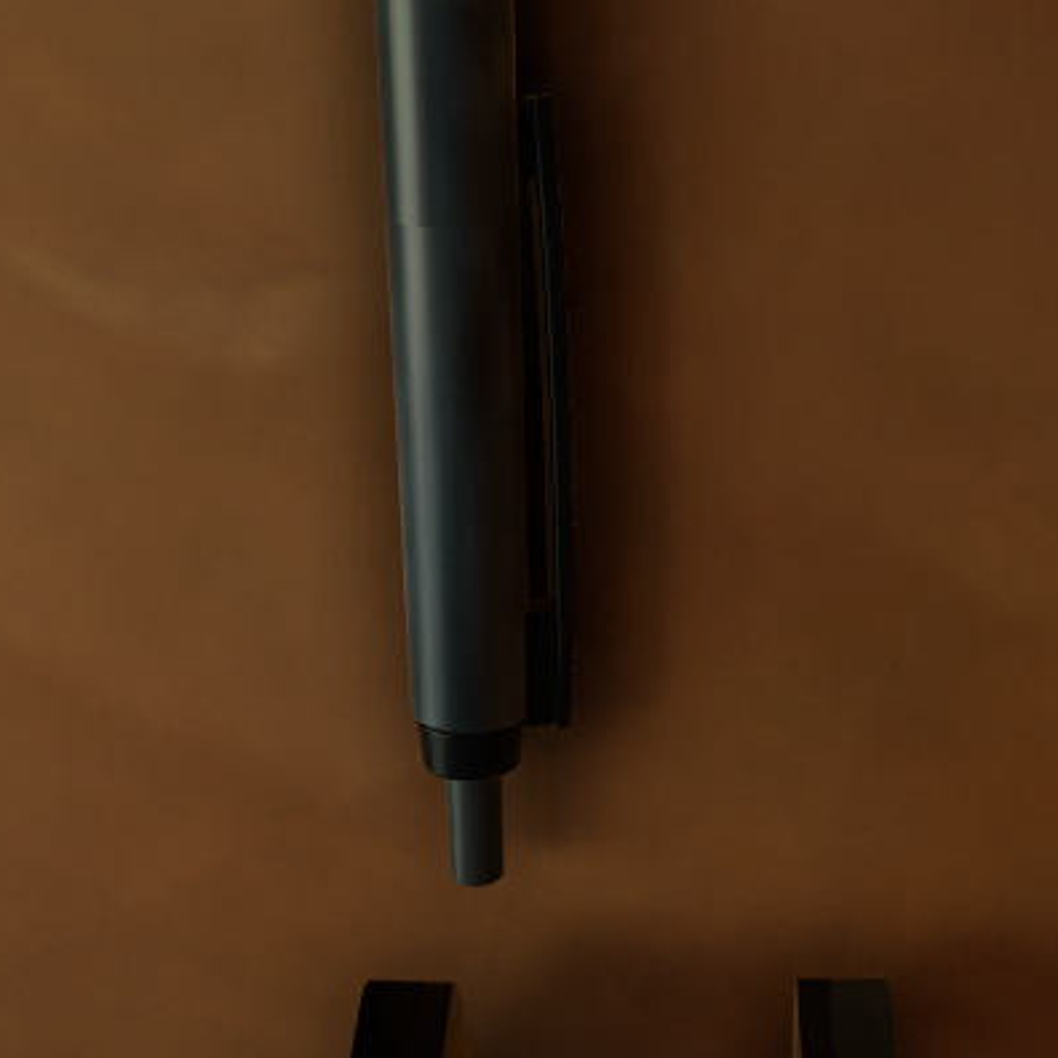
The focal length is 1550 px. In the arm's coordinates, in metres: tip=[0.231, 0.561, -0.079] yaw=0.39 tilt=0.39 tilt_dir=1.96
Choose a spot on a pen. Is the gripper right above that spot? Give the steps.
Pen: pixel (439, 20)
Going straight down, the gripper lands at: (634, 996)
Offset right in the image ≈ -0.010 m
Offset up in the image ≈ 0.078 m
Image right, in the arm's axes = (cos(yaw), sin(yaw)) = (cos(0.39), sin(0.39)) = (0.925, 0.380)
Image up, in the arm's axes = (-sin(yaw), cos(yaw)) = (-0.380, 0.925)
Move = offset right · image right + offset up · image up = -0.010 · (0.925, 0.380) + 0.078 · (-0.380, 0.925) = (-0.039, 0.068) m
Goal = tip + move = (0.231, 0.561) + (-0.039, 0.068) = (0.192, 0.629) m
Distance to move = √((-0.039)² + 0.068²) = 0.078 m
Lined up (within 0.02 m)? 0.078 ≥ 0.02, so no
